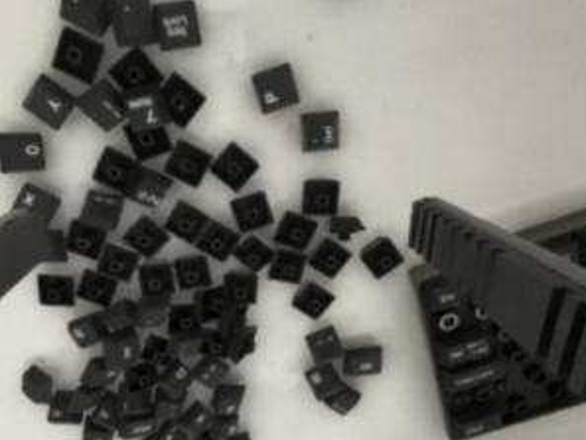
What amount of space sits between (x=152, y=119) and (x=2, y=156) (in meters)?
0.070

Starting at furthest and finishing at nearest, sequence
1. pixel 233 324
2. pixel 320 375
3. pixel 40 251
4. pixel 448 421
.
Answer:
pixel 448 421
pixel 320 375
pixel 233 324
pixel 40 251

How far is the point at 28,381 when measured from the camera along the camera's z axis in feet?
0.652

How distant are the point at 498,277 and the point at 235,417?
0.678 ft

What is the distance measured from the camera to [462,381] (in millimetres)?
231

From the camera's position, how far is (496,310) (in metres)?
0.071

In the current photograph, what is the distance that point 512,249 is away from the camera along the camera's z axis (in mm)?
71

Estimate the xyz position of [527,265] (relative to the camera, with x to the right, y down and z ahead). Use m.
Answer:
(0.036, 0.007, 0.065)

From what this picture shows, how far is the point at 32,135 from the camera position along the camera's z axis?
0.538ft

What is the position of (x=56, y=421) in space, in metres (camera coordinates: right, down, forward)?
(-0.136, 0.115, 0.205)

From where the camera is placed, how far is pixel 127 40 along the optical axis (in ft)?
0.502

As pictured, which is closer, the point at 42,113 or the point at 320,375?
the point at 42,113

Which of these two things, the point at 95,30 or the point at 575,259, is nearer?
the point at 95,30

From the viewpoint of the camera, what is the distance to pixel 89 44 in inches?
6.21

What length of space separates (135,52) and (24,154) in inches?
2.68

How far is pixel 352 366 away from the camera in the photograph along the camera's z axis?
22.6 cm

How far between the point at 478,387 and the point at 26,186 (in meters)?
0.272

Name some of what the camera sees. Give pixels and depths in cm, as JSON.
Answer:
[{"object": "loose black keycap", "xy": [277, 97], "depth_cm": 17.0}]
